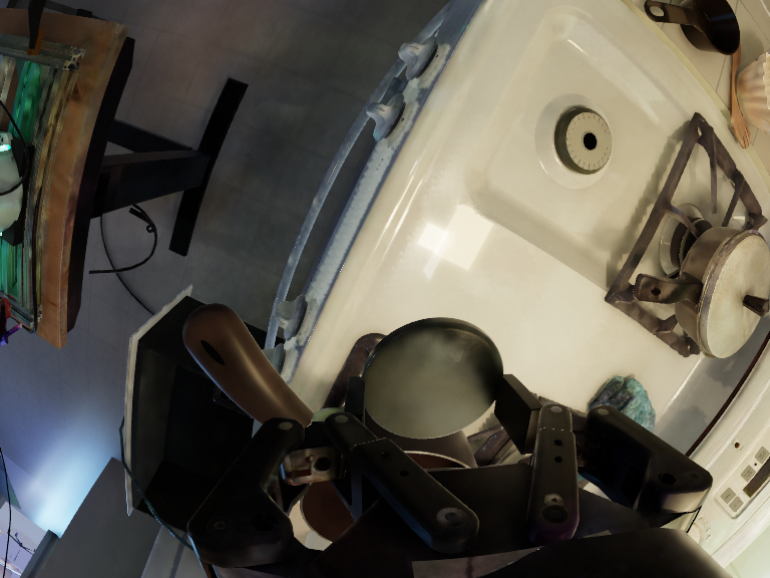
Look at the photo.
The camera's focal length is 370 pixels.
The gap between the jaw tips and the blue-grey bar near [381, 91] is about 39 cm.
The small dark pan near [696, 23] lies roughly 45 cm from the fingertips.
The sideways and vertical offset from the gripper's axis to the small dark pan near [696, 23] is 31 cm right and 32 cm up.
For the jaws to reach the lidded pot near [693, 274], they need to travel 33 cm right, 4 cm up and 13 cm forward.
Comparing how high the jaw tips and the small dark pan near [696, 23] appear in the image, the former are lower.
